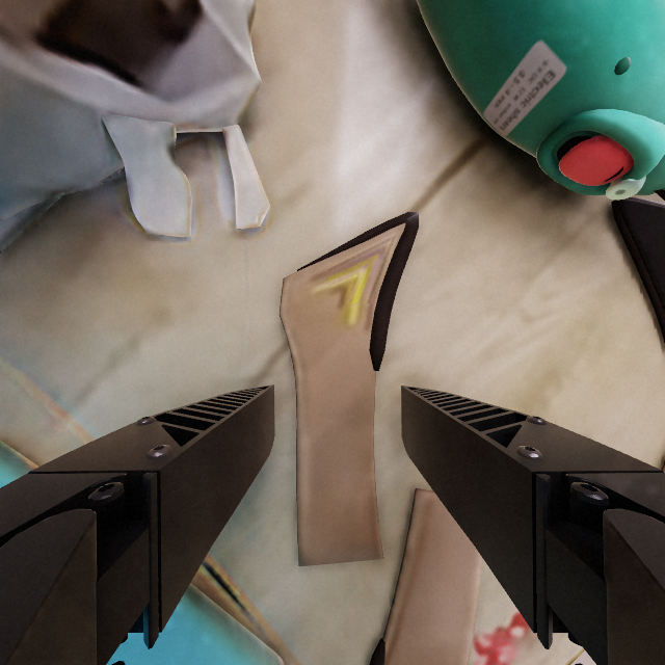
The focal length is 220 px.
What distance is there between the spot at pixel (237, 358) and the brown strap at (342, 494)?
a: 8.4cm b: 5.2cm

a

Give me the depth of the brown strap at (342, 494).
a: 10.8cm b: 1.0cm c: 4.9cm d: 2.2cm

a

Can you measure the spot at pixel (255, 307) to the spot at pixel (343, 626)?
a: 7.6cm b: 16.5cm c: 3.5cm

b

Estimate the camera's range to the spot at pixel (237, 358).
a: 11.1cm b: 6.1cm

a

